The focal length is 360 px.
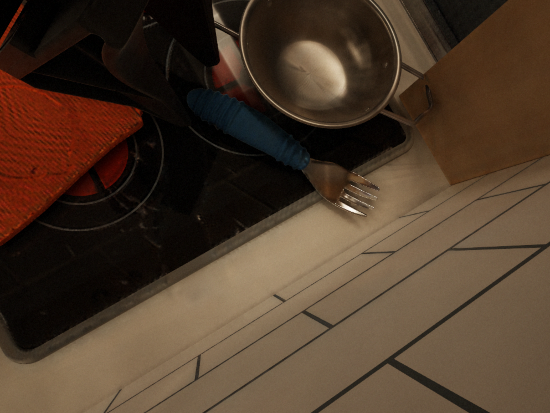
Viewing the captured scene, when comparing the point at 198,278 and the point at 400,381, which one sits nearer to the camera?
the point at 400,381

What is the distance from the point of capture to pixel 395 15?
0.27 m

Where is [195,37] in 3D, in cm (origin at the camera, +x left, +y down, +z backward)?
(4.2, -8.8, -19.1)

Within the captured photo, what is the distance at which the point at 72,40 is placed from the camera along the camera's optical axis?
9.3 centimetres

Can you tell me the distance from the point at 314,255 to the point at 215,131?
0.327ft

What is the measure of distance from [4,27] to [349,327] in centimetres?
16.4

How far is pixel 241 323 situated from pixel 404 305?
0.11 m

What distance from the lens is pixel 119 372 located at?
0.661 ft

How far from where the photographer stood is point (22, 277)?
0.20 metres

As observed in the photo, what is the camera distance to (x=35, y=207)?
0.20 metres

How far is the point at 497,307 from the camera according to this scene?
2.93 inches

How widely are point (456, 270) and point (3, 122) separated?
0.23 meters

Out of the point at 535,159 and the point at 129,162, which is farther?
the point at 129,162

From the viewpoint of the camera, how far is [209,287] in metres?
0.22

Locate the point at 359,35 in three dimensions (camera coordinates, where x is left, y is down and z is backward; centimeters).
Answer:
(-5.6, -11.3, -24.1)

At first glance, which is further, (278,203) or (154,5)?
(278,203)

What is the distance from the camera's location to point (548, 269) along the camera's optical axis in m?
0.08

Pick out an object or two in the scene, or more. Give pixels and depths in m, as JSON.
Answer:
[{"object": "wok", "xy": [340, 75], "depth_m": 0.246}]
